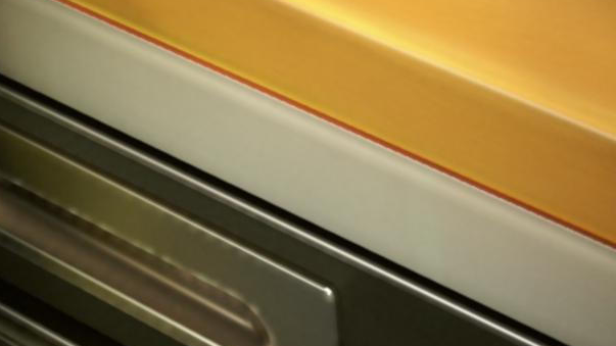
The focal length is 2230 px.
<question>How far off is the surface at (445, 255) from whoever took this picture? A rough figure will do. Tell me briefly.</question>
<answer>It's roughly 57 centimetres from the lens.</answer>
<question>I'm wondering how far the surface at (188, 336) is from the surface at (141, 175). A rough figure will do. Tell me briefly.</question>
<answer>They're about 6 centimetres apart.</answer>
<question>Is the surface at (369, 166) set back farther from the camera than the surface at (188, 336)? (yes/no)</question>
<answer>no</answer>
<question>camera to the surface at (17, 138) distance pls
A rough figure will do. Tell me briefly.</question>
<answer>It's roughly 67 centimetres from the lens.</answer>
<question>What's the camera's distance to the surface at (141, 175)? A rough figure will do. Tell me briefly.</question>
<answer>Close to 64 centimetres.</answer>
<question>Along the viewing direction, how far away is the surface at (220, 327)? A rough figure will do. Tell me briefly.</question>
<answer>About 67 centimetres.</answer>
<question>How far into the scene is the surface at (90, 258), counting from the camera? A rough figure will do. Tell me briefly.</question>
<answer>Roughly 69 centimetres from the viewpoint.</answer>
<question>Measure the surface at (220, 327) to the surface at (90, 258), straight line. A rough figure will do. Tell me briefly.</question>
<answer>I'd say 5 centimetres.</answer>
